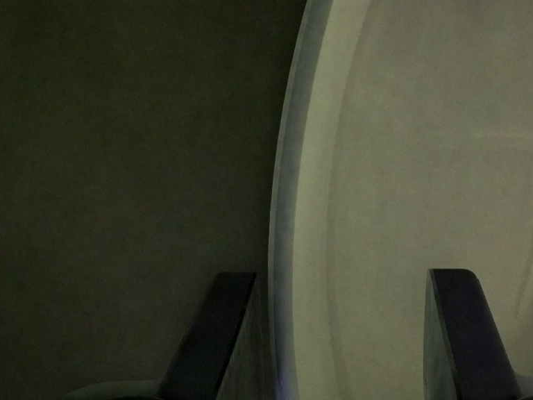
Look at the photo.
| range to the spot at pixel (x=275, y=63) from gripper tips | 4.9 centimeters |
| sideways and up-down gripper shift to the spot at pixel (x=173, y=92) | left: 2.6 centimeters and up: 3.5 centimeters |
| forward distance from fingertips along the tool axis to the spot at pixel (x=173, y=92) | 1.1 centimeters |
